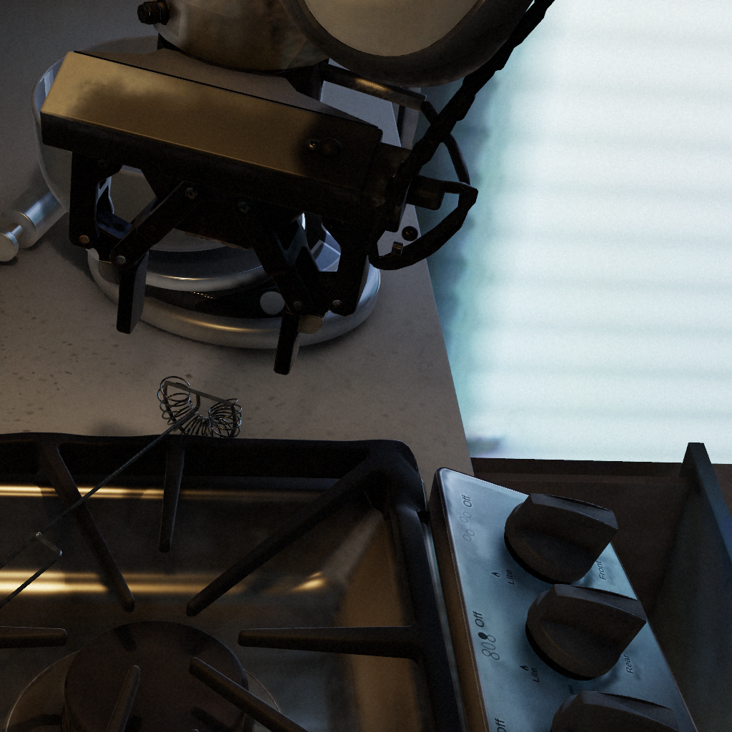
Q: Looking at this photo, what's the depth of the wire coil utensil at (x=211, y=416) (inches)? Return JSON.
A: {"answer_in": 40.6}
Q: What's the z-distance of the range knob at (x=575, y=526) from the camera (inches)? Return JSON.
A: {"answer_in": 39.9}
Q: Could you estimate how much farther the point at (x=369, y=286) is from the camera than the point at (x=172, y=205) (inches)? Return JSON.
A: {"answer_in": 13.4}
